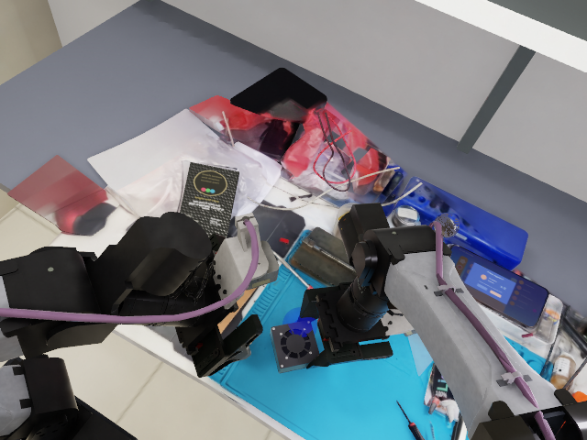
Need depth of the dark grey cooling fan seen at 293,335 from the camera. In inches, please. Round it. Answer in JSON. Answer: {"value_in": 26}
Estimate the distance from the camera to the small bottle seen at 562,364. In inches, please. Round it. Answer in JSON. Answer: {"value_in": 30}
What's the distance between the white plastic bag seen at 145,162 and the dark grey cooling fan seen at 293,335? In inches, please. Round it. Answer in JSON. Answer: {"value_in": 18}
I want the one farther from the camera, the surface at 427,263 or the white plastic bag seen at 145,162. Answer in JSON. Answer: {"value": "white plastic bag seen at 145,162"}
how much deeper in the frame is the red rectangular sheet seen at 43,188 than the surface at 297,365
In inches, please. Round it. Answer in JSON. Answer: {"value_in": 8}
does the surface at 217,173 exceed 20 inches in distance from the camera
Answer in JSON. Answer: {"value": true}
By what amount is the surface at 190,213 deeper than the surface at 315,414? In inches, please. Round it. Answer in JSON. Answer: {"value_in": 5}
